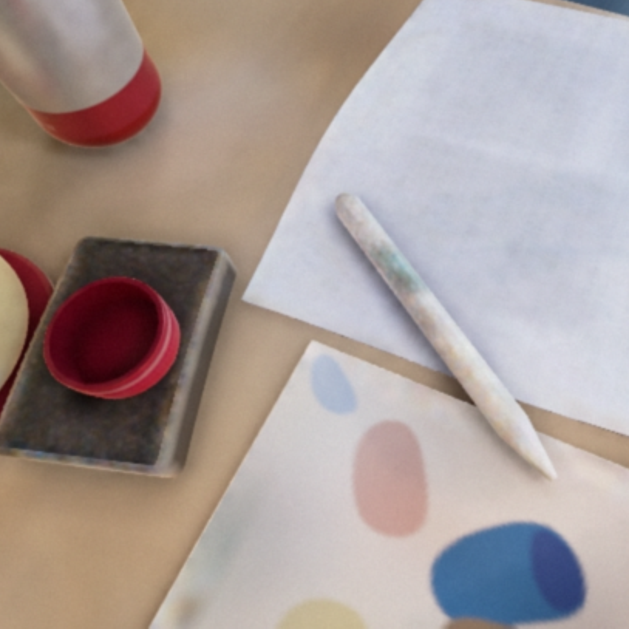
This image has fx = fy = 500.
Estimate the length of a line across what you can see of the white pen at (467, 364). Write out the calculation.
True span: about 13.8 cm
Opposite edges: (339, 194), (553, 479)
Span in pixels = sqrt((553 - 339)^2 + (479 - 194)^2) = 356 px
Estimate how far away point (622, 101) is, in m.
0.247
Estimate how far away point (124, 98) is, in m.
0.225
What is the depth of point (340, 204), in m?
0.216
